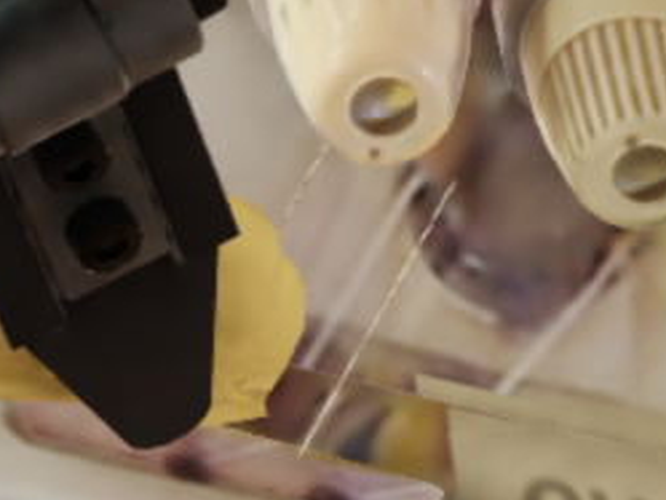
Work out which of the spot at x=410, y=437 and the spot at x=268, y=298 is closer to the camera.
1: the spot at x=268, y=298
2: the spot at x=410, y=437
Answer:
1
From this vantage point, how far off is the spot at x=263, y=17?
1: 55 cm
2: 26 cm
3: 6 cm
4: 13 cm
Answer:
1
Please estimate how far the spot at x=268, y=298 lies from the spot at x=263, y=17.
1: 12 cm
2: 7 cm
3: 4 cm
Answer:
1
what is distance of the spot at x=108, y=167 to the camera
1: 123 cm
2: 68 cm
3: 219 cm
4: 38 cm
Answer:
4
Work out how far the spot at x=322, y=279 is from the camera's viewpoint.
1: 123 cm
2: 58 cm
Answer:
2
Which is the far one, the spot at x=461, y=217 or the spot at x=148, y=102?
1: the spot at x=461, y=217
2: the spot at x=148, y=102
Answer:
1
